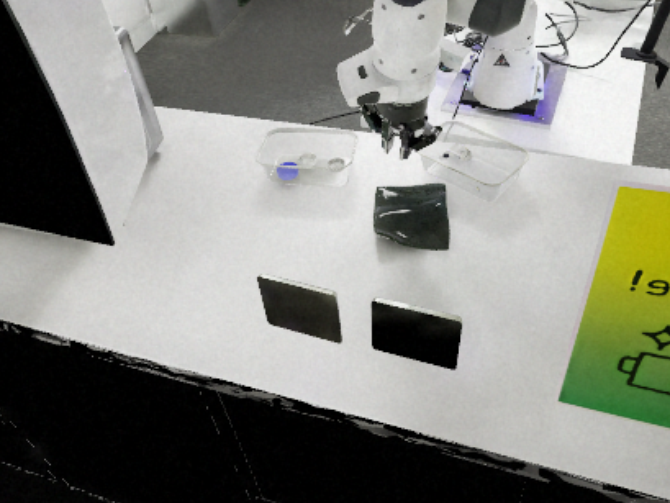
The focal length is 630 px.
**Question:** please estimate depth for the clear container at pixel (313,141)
Measure in millimetres. Number only.
**Answer:** 1155

**Question:** What's the depth to point (484,395), in millimetres? Number only.
**Answer:** 810

**Question:** Is point (333,112) in front of point (274,287), as seen from the camera? Answer yes or no.
**Answer:** no

**Question:** How far does the camera sit from point (181,274), in millimetres? Number only.
**Answer:** 1003

